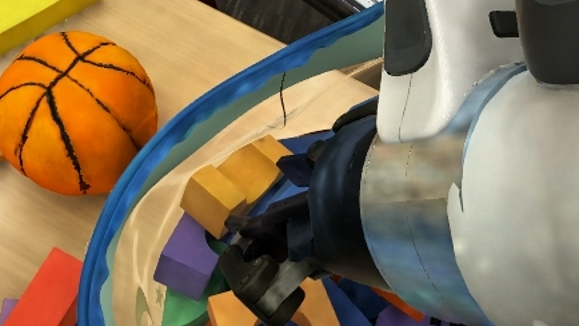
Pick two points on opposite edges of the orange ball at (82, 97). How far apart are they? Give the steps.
True size ≈ 13.0 cm
Opposite edges: (23, 174), (122, 48)
Size in the image = √((122 − 23)² + (174 − 48)²) = 160 px
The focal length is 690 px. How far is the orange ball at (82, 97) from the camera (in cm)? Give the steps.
Distance = focal length × true size ÷ size in the image = 690 × 13.0 ÷ 160 = 56.1 cm
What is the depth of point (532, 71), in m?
0.174
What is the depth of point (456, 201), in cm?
19.1
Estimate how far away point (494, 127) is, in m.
0.190
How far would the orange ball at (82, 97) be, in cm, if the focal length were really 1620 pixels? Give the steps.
Distance = focal length × true size ÷ size in the image = 1620 × 13.0 ÷ 160 = 131.6 cm
